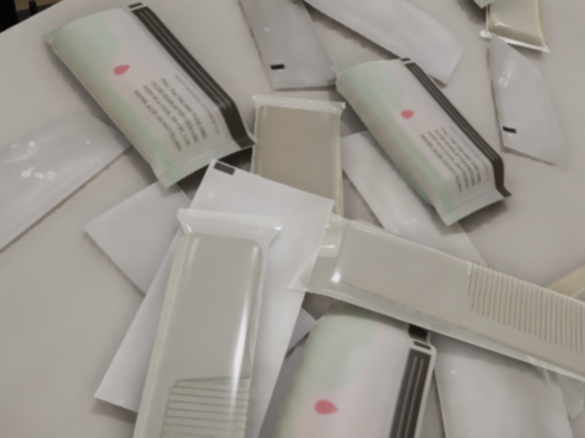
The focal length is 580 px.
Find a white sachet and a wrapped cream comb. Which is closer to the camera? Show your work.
White sachet: pixel (11, 184), depth ≈ 19.8 cm
Wrapped cream comb: pixel (222, 359), depth ≈ 17.0 cm
Compare the depths: 17.0 < 19.8
Answer: wrapped cream comb
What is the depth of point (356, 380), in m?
0.179
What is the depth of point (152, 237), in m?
0.202
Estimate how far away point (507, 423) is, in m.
0.196
